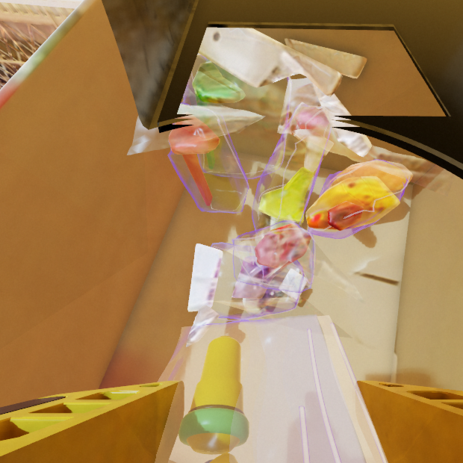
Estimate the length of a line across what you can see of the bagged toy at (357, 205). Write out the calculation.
True size: about 6.9 cm
Edges: (341, 171), (368, 227)
Size in the image = sqrt((368 - 341)^2 + (227 - 171)^2) = 62 px
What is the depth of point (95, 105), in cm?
14.7
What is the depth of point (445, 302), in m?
0.17
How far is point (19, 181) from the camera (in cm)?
11.8
